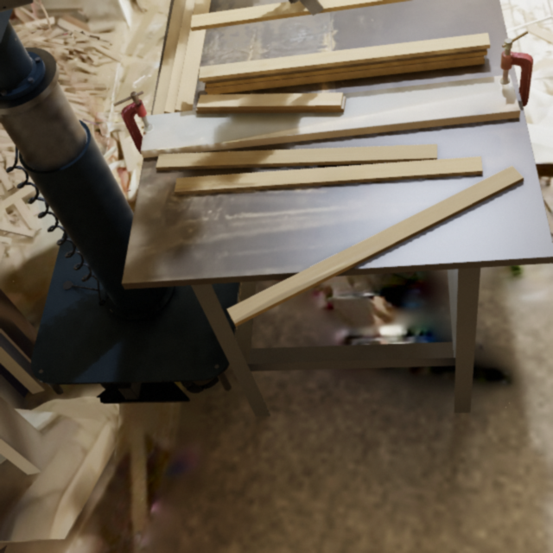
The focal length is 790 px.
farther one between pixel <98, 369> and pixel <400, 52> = pixel <98, 369>
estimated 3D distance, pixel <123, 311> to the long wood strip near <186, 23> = 2.5 ft
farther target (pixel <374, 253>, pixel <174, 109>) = pixel <174, 109>
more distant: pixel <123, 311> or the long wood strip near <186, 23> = pixel <123, 311>
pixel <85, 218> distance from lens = 5.6 ft
